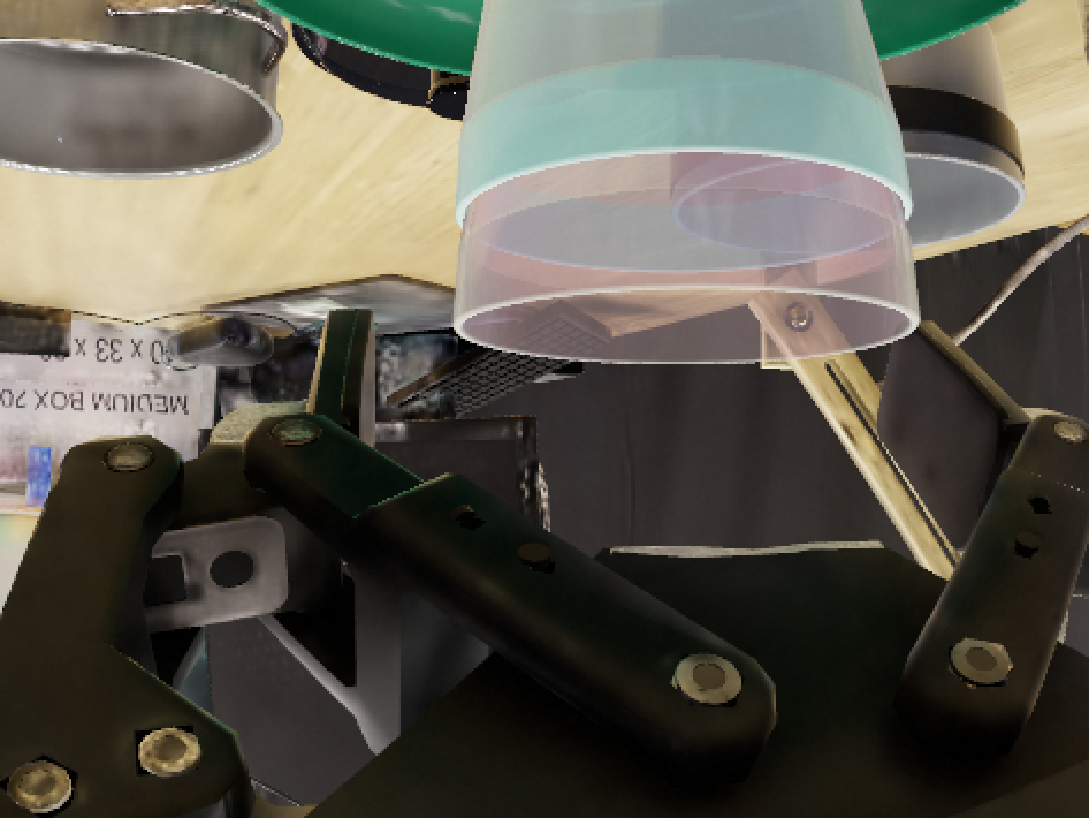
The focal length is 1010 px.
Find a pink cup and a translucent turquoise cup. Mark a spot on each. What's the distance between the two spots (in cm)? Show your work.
Pink cup: pixel (816, 286), depth ≈ 12.0 cm
Translucent turquoise cup: pixel (673, 10), depth ≈ 12.9 cm
Difference in the image plane ≈ 4.1 cm
Depth difference = 12.9 - 12.0 = 0.9 cm
Total distance = √(difference in the image plane² + depth difference²) = √(4.1² + 0.9²) = 4.2 cm
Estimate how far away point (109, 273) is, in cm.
77.9
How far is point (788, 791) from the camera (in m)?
0.068
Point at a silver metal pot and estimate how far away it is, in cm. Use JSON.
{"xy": [35, 67], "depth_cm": 32.7}
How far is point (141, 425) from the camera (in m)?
1.175
